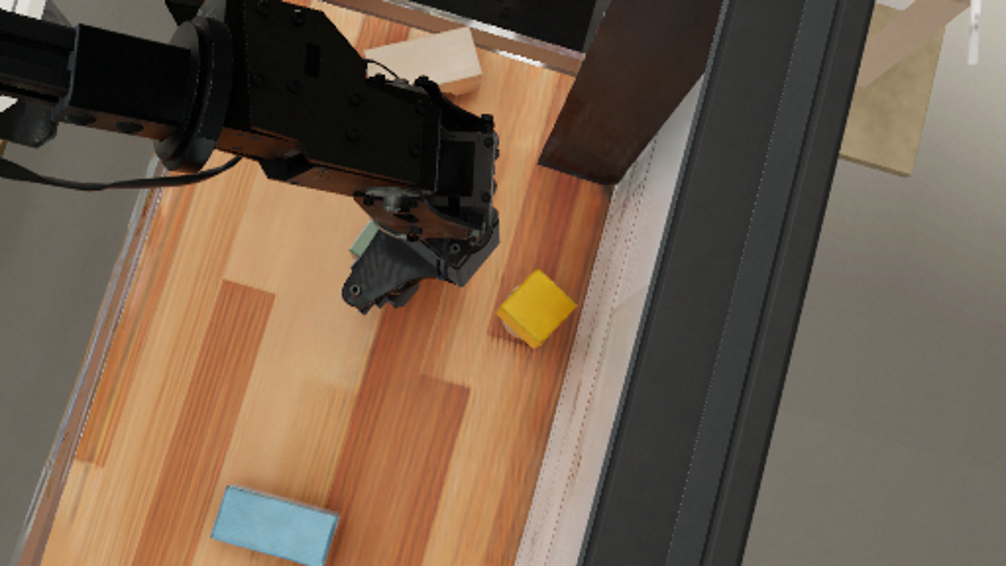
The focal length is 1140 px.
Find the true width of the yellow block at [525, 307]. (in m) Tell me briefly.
Around 0.032 m across.
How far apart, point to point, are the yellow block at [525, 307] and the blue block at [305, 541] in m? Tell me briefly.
I get 0.168 m.
